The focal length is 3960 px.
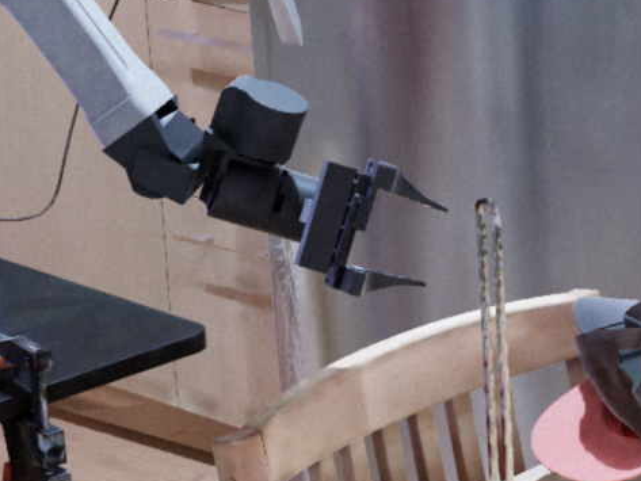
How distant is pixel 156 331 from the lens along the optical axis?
140.77 inches

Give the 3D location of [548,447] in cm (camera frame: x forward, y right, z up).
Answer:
(340.5, 19.6, -17.9)

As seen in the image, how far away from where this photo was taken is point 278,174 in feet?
10.977

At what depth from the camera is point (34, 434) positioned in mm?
3446

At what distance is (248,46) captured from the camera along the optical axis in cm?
531.8

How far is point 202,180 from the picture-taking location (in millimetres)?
3374

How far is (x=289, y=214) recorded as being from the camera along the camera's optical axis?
10.952 feet

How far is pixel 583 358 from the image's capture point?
3379mm

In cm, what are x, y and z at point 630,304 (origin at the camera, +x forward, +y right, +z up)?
(352.9, 27.7, -5.7)

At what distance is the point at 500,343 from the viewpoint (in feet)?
10.561

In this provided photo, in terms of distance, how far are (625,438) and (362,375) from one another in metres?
0.241
